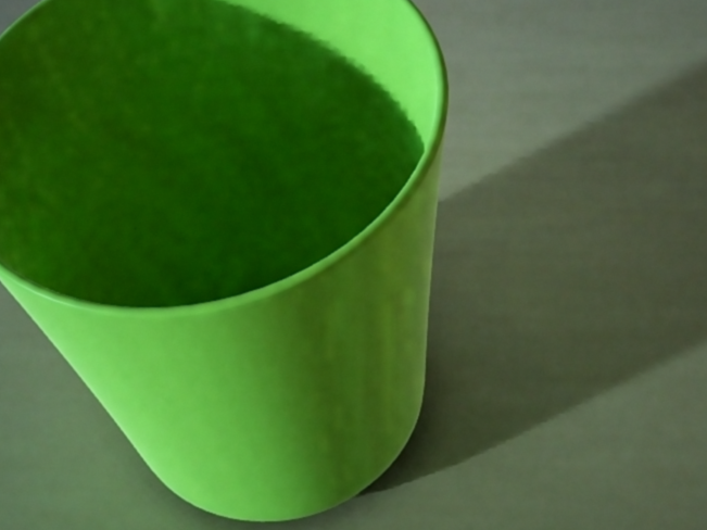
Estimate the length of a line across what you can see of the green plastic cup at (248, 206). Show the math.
Physical size ≈ 7.3 cm
Opposite edges: (64, 356), (441, 51)
Size in the image = √((441 − 64)² + (356 − 51)²) = 485 px
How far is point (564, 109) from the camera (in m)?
0.322
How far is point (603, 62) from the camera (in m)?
0.330
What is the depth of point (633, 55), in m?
0.329
